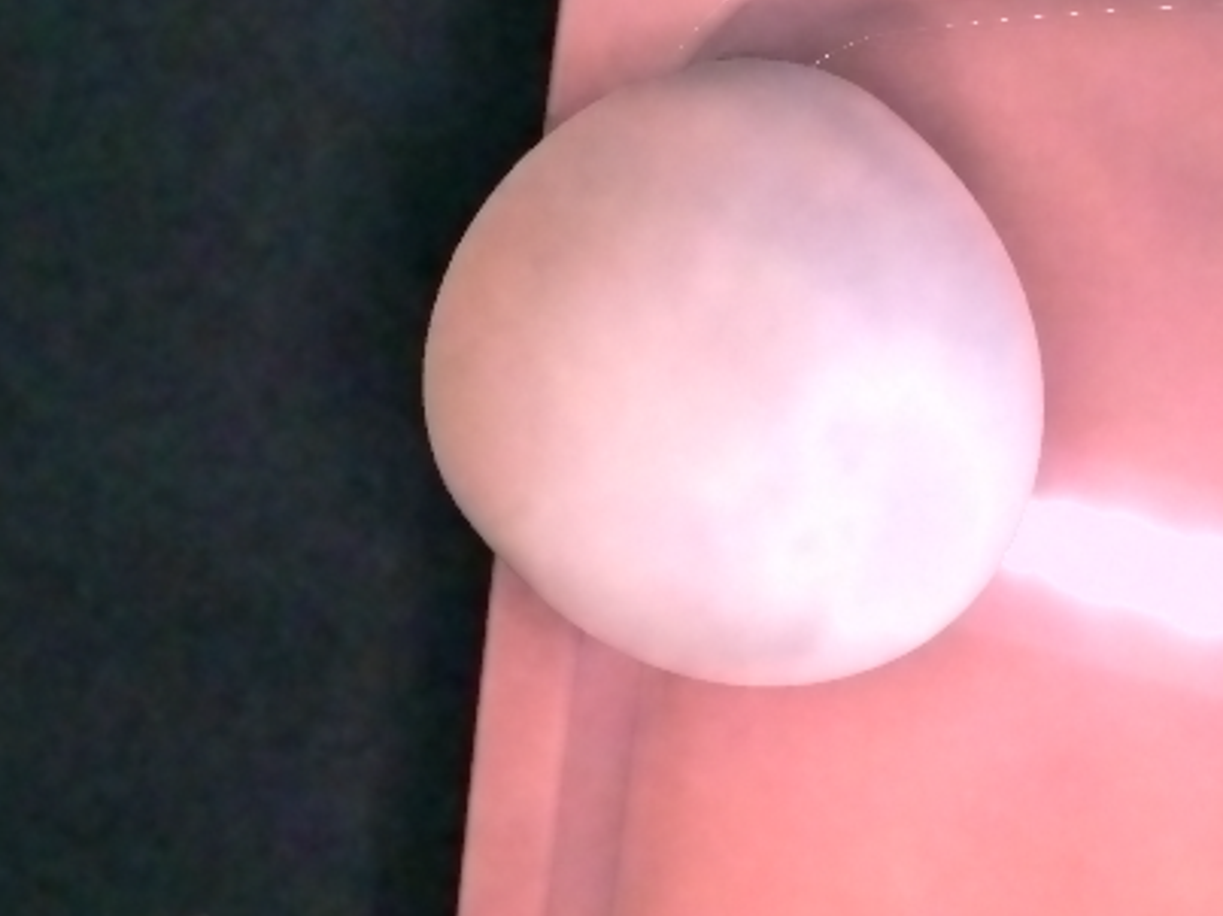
[request] Determine the physical width of the white egg at (638,417). I need it in cm. Format: JSON
[reply] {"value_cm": 3.8}
[request] Tell me the distance from the viewpoint to the white egg at (638,417). I need it in cm. Format: JSON
[reply] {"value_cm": 19.6}
